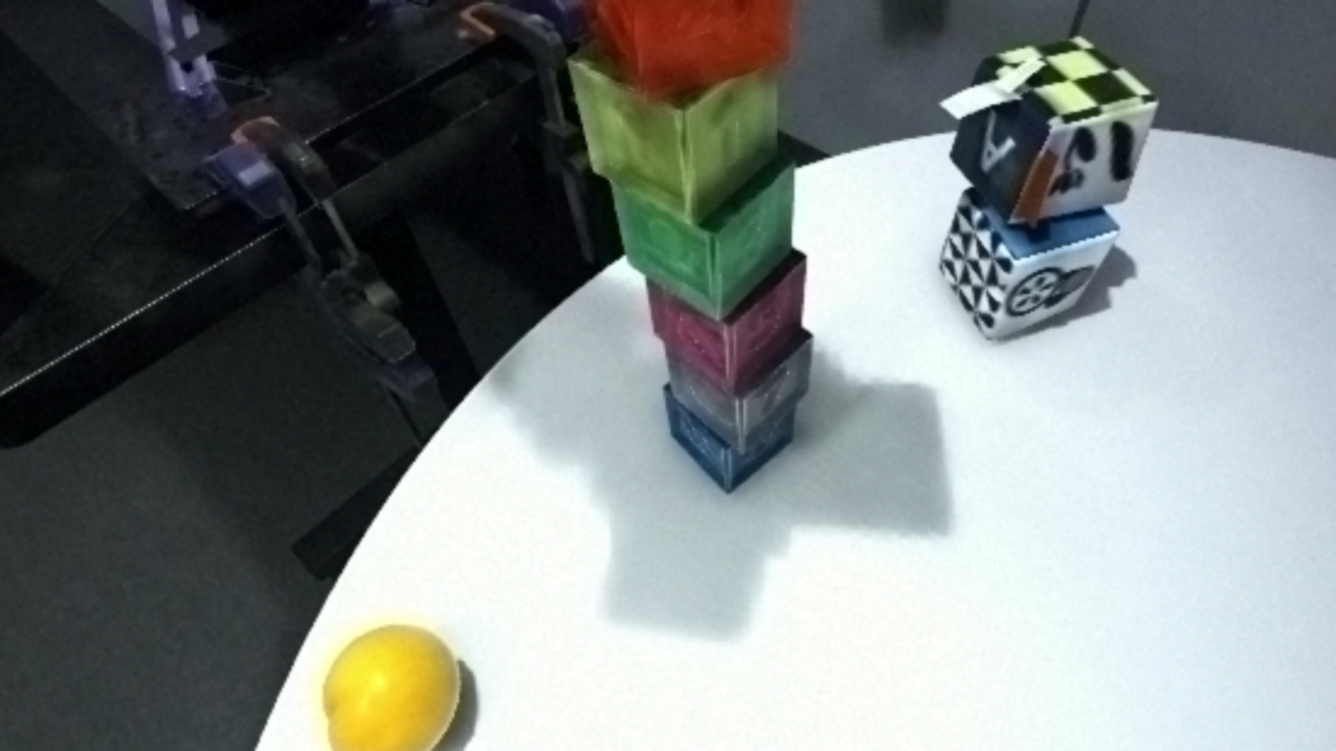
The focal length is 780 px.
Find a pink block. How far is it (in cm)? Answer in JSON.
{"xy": [761, 309], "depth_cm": 34.6}
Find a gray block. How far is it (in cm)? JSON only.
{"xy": [768, 402], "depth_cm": 39.9}
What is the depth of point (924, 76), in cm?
142.9
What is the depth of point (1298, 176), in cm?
60.9
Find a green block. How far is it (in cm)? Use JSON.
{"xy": [759, 212], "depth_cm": 31.3}
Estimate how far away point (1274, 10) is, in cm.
100.3
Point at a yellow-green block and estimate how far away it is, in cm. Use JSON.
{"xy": [705, 151], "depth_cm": 27.6}
